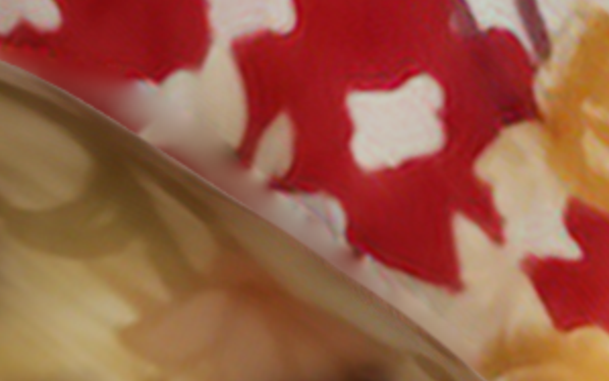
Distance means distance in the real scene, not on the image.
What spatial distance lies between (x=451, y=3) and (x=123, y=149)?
0.142 m

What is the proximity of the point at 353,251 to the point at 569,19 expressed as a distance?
0.139 meters

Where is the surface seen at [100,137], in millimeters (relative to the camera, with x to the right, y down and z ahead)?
(-63, -18, 226)

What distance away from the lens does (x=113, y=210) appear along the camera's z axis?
0.204 metres

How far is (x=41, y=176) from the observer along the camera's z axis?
20.4cm

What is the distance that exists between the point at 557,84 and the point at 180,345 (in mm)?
187

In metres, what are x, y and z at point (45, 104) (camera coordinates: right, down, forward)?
(-0.080, -0.028, 0.227)

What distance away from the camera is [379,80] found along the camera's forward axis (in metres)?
0.276

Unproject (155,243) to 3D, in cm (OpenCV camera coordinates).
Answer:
(-4.1, 1.5, 20.1)

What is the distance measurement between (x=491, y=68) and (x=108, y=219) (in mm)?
164

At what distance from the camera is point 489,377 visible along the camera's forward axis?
0.920 feet

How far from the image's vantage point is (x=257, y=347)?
19.1cm

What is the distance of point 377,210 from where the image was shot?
284mm

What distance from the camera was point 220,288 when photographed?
19.8 cm

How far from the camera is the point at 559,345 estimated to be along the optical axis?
27.6cm

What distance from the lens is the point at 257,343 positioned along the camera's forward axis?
0.627 feet

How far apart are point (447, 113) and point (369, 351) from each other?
0.118m

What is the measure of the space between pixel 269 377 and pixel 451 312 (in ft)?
0.397
